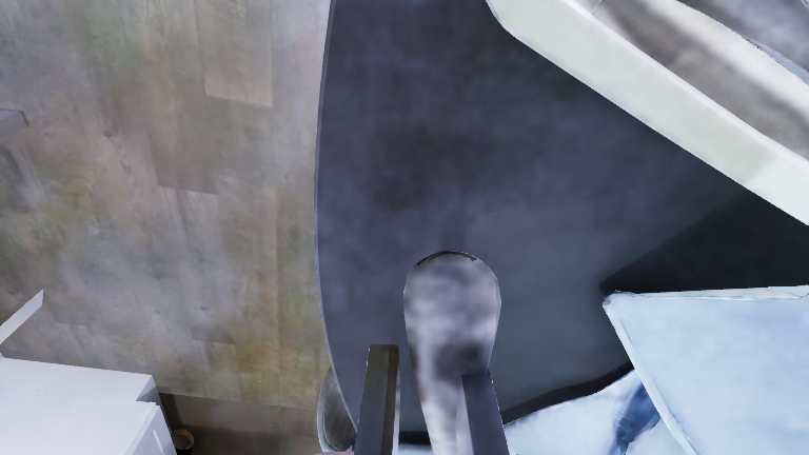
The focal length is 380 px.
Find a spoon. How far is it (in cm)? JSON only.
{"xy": [462, 298], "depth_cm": 7.3}
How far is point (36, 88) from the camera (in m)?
0.84
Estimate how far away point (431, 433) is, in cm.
10.1
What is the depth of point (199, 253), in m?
1.11
